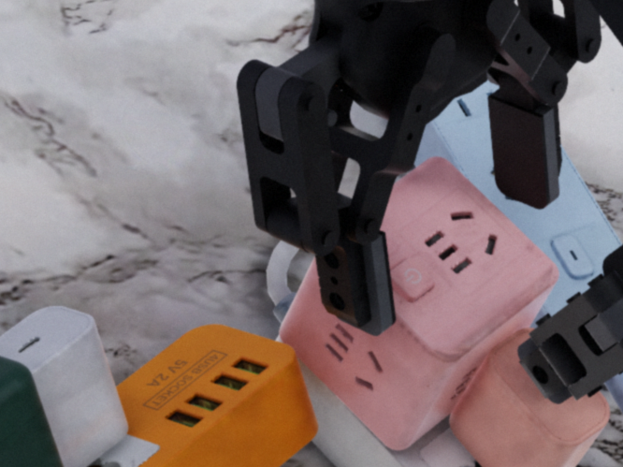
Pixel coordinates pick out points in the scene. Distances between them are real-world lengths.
How far from point [302, 356] is point [42, 157]? Reply in plain English. About 0.128 metres apart.
How far from point [10, 215] is point [608, 74]? Reply in plain English. About 0.249 metres apart.
How far from point [378, 121] is point [196, 429]? Reply in plain English. About 0.195 metres apart.
Guess how far point [237, 178] is from the lens. Reply in plain English. Estimated at 1.096 metres.
